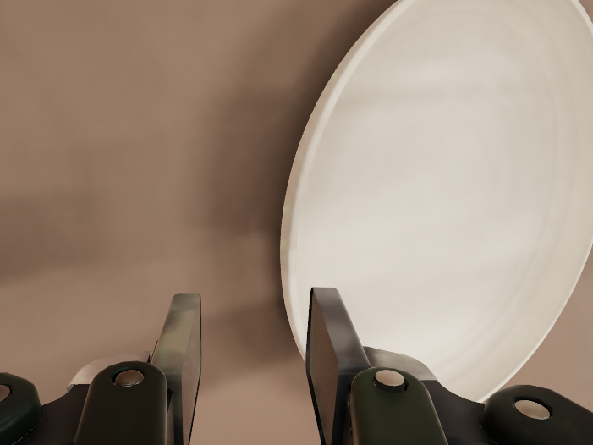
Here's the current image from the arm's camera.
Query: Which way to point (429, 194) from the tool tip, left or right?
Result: right
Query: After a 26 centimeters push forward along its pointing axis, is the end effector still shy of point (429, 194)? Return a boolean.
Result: False
